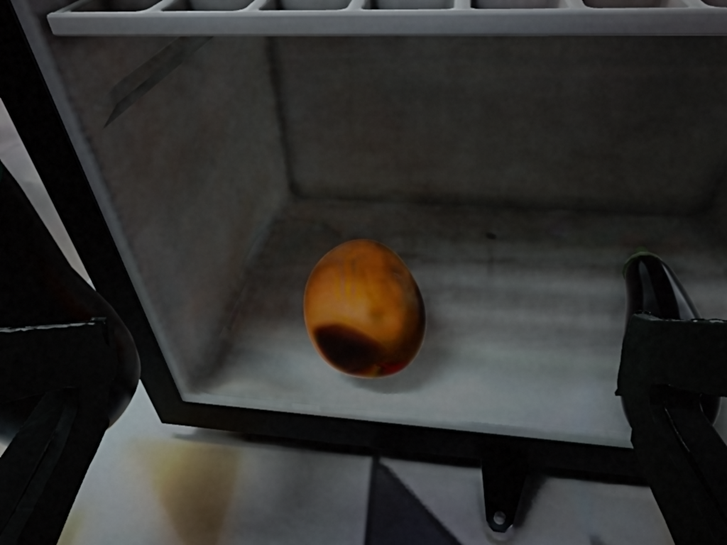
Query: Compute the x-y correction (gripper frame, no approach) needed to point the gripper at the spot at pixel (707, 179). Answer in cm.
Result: Right 26.6 centimeters, then down 3.2 centimeters.
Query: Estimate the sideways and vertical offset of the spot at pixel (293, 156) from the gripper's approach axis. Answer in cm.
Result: Left 6.0 centimeters, then down 2.1 centimeters.
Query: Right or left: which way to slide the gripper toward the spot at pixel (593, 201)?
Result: Right.
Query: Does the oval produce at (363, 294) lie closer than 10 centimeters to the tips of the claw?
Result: No.
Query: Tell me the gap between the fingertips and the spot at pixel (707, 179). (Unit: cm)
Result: 42.9 centimeters.
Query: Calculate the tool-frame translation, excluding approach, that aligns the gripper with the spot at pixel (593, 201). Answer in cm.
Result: Right 18.9 centimeters, then down 5.4 centimeters.
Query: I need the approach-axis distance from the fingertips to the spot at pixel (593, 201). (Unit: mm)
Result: 354 millimeters.
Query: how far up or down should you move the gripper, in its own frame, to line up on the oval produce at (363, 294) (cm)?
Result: Down 6.9 centimeters.
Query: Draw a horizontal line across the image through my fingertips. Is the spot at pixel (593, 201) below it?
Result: No.
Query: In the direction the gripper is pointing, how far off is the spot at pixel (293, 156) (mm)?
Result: 383 millimeters.
